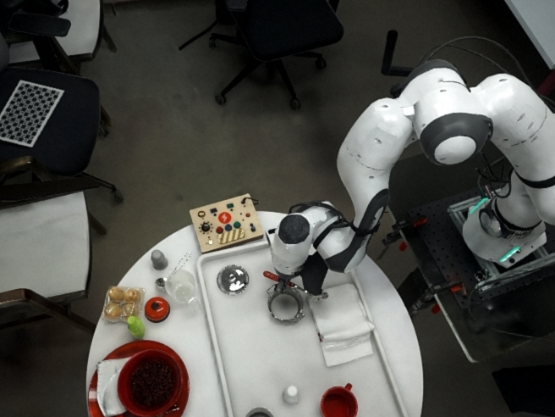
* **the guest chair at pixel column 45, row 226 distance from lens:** 6.1 feet
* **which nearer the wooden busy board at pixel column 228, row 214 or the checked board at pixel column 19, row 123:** the wooden busy board
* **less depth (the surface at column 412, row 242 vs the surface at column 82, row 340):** the surface at column 412, row 242
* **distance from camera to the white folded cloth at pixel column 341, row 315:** 4.6 feet
